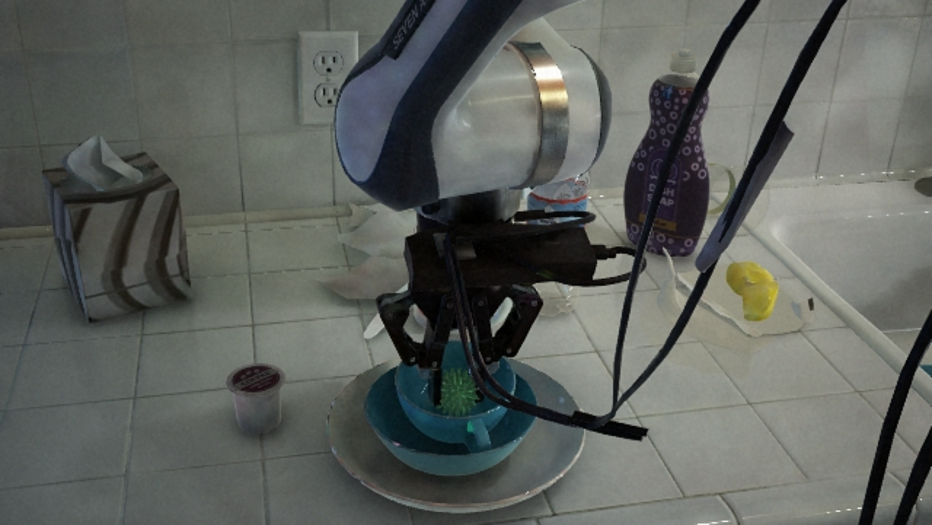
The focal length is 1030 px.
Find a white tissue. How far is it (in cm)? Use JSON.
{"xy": [91, 153], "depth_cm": 105.4}
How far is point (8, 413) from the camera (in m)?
0.922
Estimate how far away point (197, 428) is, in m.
0.910
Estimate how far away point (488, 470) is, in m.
0.858
